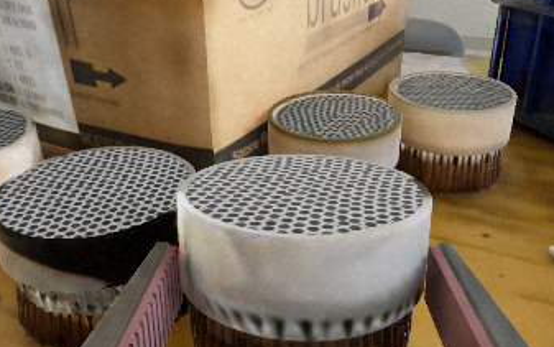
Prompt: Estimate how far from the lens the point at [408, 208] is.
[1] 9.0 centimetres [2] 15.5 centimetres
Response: 2

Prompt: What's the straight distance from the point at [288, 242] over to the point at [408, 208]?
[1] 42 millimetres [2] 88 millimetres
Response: 1

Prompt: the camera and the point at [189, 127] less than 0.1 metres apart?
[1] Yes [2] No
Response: 2

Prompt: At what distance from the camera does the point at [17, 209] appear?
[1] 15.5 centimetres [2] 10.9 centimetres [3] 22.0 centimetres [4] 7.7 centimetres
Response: 3

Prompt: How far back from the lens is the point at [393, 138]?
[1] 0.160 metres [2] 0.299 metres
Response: 2

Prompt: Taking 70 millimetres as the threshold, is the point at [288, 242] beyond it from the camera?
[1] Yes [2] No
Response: 1

